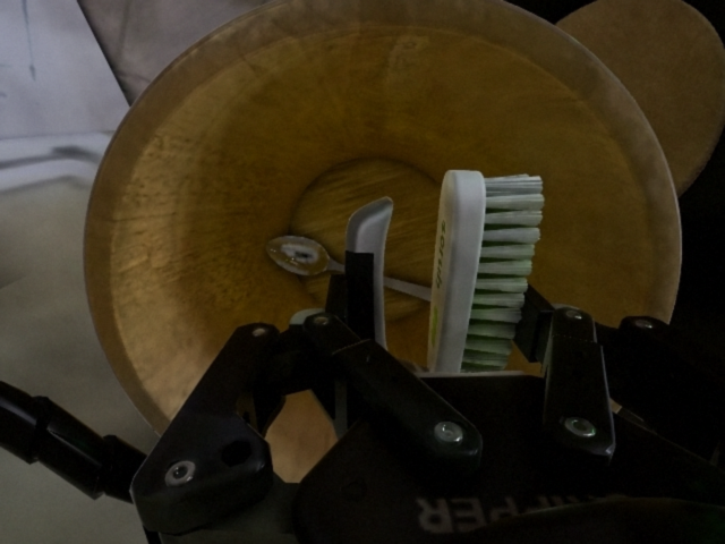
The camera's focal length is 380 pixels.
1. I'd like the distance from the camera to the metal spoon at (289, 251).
12.6 inches
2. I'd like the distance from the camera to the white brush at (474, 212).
5.1 inches
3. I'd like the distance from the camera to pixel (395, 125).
10.1 inches
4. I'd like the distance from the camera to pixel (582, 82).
6.2 inches
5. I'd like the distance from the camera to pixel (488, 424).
3.2 inches
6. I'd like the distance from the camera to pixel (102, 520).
9.4 inches
